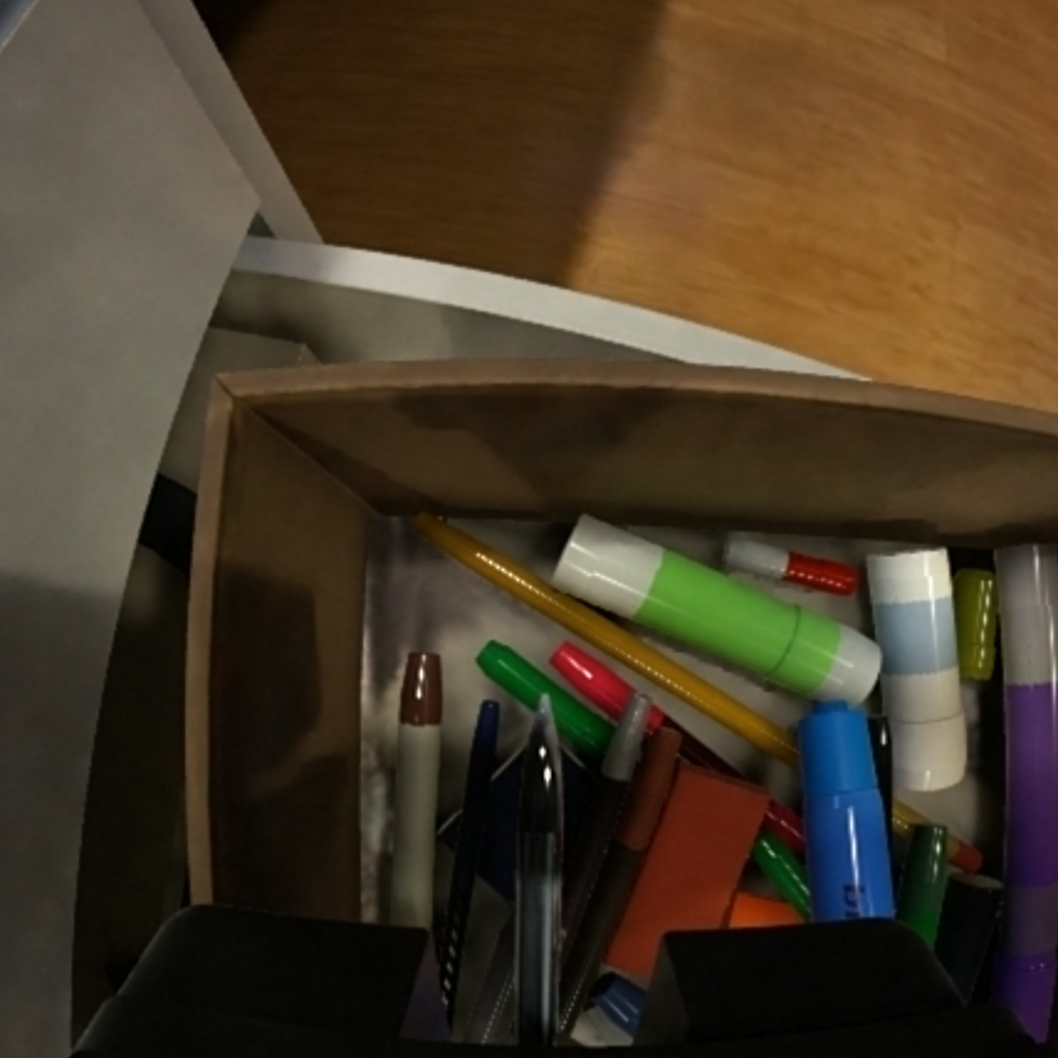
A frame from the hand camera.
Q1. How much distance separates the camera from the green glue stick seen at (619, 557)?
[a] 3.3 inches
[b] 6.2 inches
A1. b

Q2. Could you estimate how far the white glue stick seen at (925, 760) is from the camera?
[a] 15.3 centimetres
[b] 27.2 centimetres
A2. a

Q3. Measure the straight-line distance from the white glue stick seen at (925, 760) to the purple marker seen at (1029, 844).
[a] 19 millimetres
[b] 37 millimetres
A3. b

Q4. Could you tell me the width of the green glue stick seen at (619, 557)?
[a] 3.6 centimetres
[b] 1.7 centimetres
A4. b

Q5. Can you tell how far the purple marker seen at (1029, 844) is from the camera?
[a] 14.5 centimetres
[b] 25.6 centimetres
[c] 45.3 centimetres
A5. a

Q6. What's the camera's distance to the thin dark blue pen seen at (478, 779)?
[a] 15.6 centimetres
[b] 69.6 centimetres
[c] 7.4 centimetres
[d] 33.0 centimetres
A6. a

